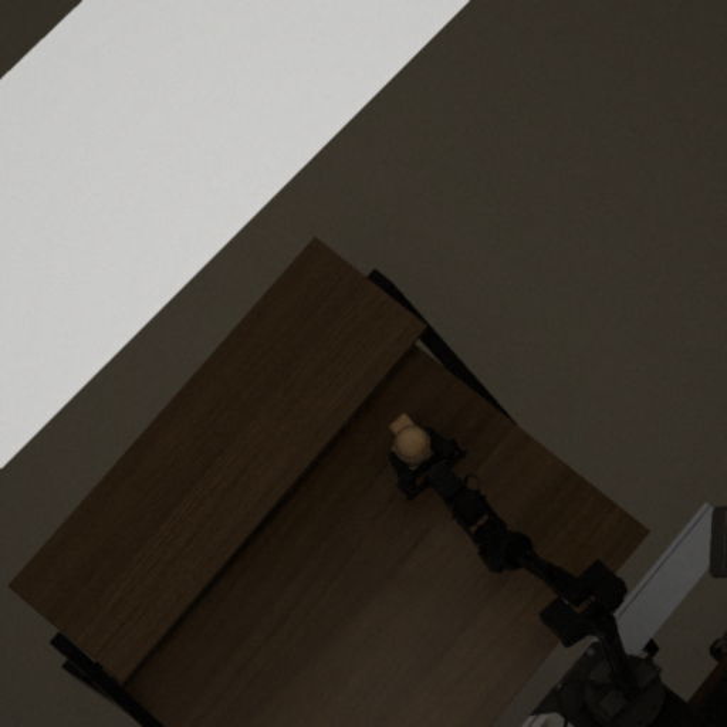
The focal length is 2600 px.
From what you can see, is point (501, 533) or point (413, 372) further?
point (413, 372)

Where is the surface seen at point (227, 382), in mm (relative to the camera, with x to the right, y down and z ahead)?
(-183, 26, 3509)

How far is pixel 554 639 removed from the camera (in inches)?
139.68

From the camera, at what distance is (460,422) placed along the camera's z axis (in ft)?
11.910

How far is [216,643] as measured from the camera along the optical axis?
354.8 cm

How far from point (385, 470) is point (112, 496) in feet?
1.290

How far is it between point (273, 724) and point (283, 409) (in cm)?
42.7

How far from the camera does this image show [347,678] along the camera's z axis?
3.535 metres

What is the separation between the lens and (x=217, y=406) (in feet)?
11.483

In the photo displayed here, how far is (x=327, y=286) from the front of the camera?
354.5cm

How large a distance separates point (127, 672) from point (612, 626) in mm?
661

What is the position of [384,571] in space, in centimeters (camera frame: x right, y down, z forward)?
(2.8, 28.6, 357.4)

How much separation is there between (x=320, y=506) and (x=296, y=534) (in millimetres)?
52

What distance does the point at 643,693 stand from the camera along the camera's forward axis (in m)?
3.439

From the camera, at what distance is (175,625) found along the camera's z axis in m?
3.555
